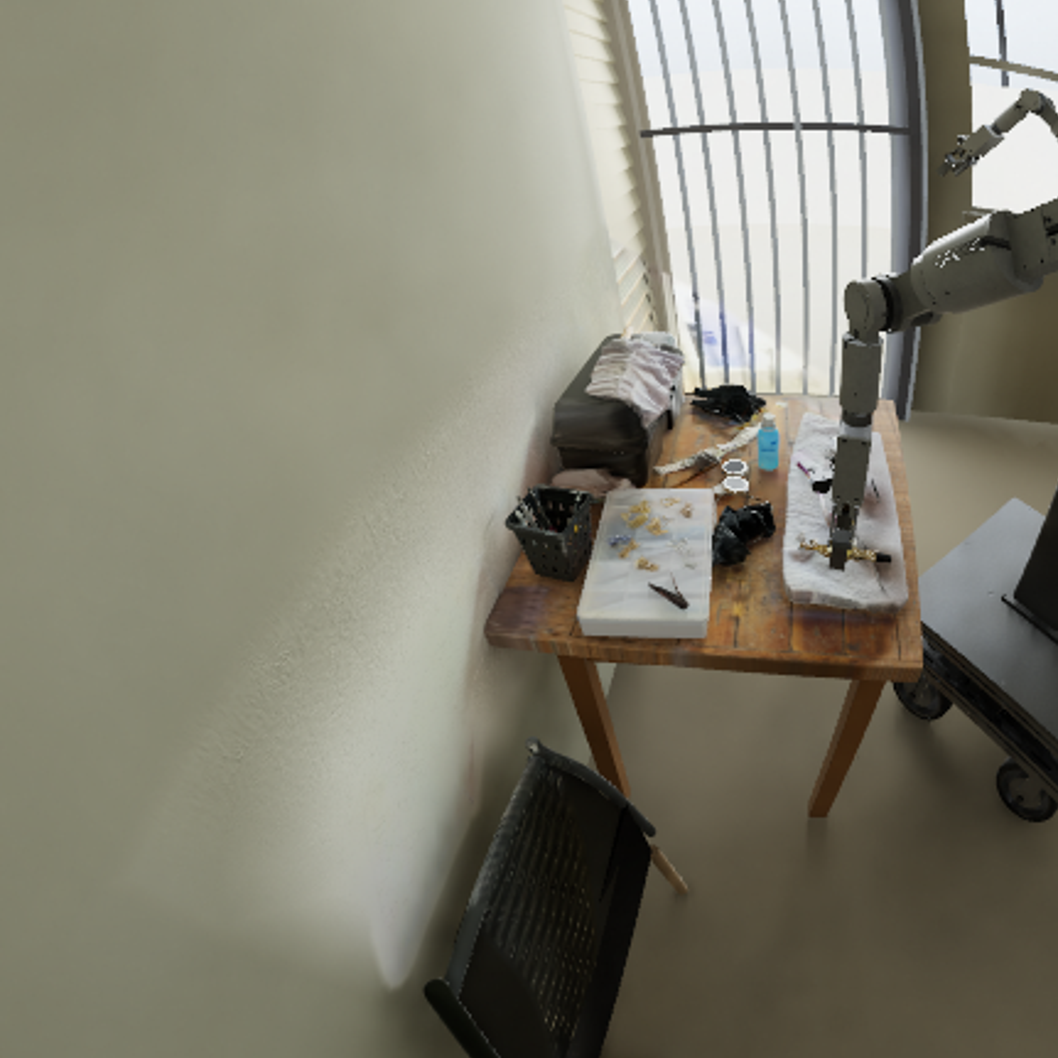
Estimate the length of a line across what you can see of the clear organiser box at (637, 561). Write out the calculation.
Actual size ≈ 18.2 cm
Edge pixels: (589, 560), (711, 564)
Size in the image = √((711 - 589)² + (564 - 560)²) = 122 px
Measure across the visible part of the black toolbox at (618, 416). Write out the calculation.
Actual size ≈ 20.9 cm
Edge pixels: (564, 389), (662, 438)
Size in the image = √((662 - 564)² + (438 - 389)²) = 110 px
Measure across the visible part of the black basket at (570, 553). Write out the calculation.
Actual size ≈ 14.5 cm
Edge pixels: (541, 576), (555, 486)
Size in the image = √((555 - 541)² + (576 - 486)²) = 91 px
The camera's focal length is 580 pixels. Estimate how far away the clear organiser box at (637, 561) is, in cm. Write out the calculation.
Distance from the camera = focal length · actual size / size in the image = 580 · 18.2 / 122 = 86.5 cm
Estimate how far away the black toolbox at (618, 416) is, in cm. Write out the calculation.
Distance from the camera = focal length · actual size / size in the image = 580 · 20.9 / 110 = 110.2 cm
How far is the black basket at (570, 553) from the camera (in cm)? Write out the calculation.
Distance from the camera = focal length · actual size / size in the image = 580 · 14.5 / 91 = 92.4 cm
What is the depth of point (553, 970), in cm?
69.4
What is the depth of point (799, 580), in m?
0.782
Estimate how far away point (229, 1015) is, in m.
0.352
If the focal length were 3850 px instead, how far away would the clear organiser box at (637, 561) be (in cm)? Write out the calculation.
Distance from the camera = focal length · actual size / size in the image = 3850 · 18.2 / 122 = 574.3 cm
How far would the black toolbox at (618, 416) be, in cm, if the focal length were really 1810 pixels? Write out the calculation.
Distance from the camera = focal length · actual size / size in the image = 1810 · 20.9 / 110 = 343.9 cm
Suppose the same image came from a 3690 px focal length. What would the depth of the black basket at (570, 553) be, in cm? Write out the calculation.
Distance from the camera = focal length · actual size / size in the image = 3690 · 14.5 / 91 = 588.0 cm
